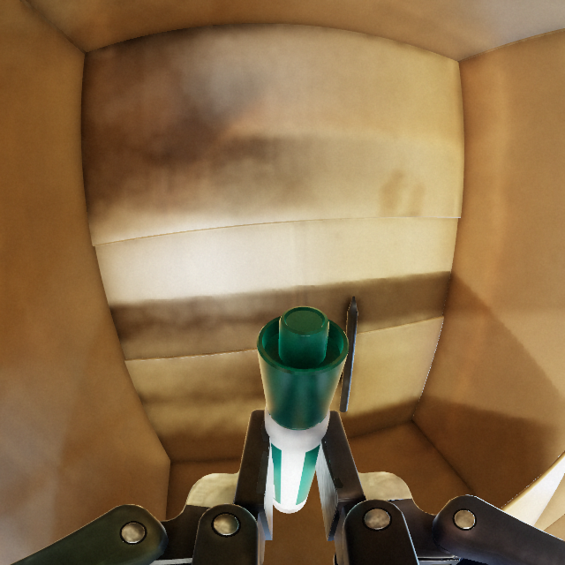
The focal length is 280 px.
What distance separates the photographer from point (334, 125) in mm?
194

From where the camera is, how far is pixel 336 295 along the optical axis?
0.817ft

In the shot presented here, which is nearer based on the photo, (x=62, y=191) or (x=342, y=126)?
(x=62, y=191)

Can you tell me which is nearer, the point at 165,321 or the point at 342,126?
the point at 342,126

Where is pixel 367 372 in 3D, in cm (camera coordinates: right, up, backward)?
(9.4, -9.9, -28.5)

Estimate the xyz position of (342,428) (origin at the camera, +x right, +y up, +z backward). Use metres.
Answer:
(0.017, -0.042, -0.071)

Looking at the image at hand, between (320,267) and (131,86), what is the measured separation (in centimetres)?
21.8

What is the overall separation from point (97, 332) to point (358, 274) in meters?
0.231

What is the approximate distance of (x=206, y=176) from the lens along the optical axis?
19.2 centimetres

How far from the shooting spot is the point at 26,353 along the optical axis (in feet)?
0.325

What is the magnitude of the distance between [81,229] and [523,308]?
36.6cm

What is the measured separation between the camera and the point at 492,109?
0.545ft

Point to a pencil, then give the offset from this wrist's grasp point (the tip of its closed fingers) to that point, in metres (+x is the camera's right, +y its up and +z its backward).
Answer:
(344, 396), offset (0.064, -0.074, -0.195)

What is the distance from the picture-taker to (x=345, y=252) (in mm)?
236

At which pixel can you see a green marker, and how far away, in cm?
[296, 479], 7.7 cm

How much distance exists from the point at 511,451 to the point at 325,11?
415 millimetres

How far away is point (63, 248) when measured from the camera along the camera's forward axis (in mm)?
147

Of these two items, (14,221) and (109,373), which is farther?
(109,373)

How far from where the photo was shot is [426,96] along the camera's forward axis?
0.193 m
